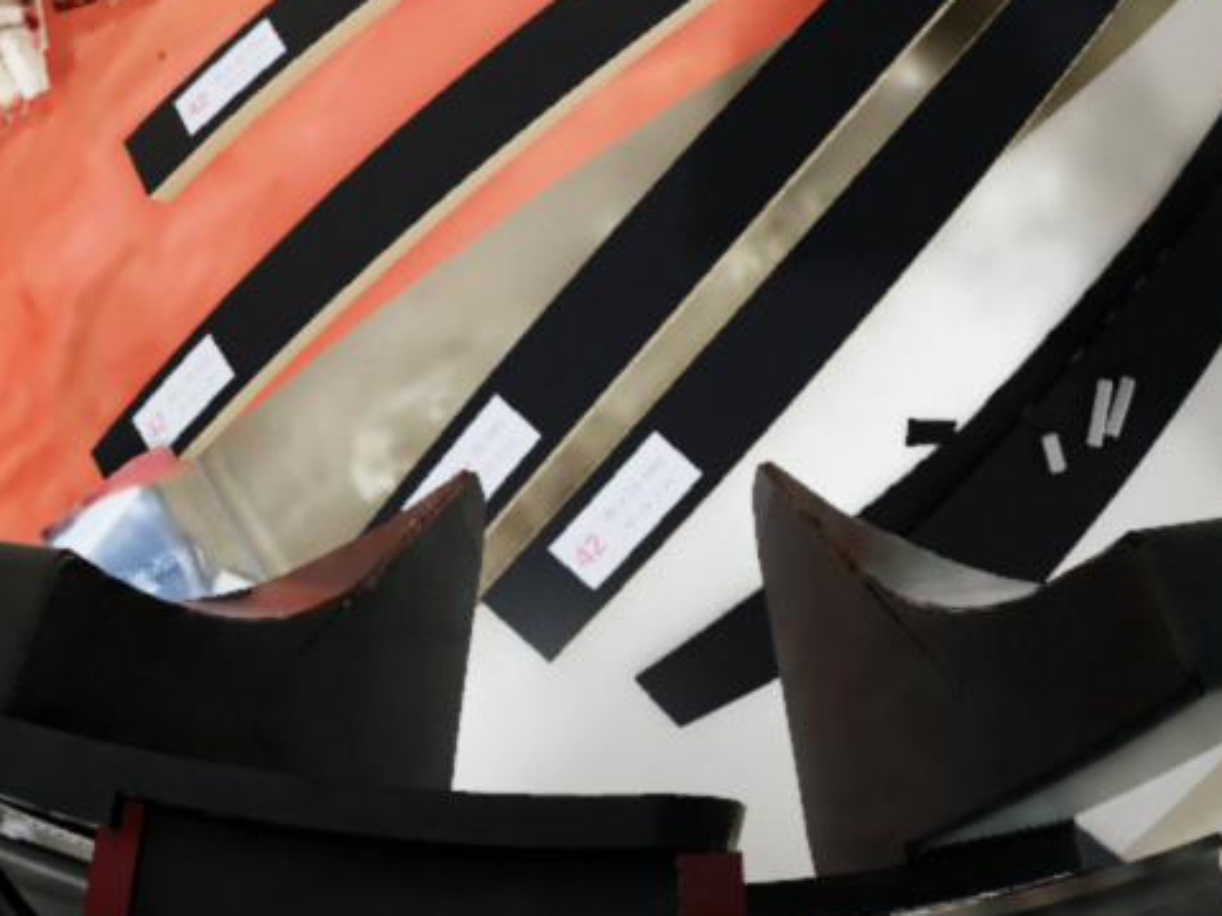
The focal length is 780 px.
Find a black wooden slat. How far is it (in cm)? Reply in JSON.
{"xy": [878, 228], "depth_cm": 28.8}
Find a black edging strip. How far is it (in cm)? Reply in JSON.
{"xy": [996, 509], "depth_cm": 28.6}
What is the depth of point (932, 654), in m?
0.065
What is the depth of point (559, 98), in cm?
30.0
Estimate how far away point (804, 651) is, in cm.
11.2
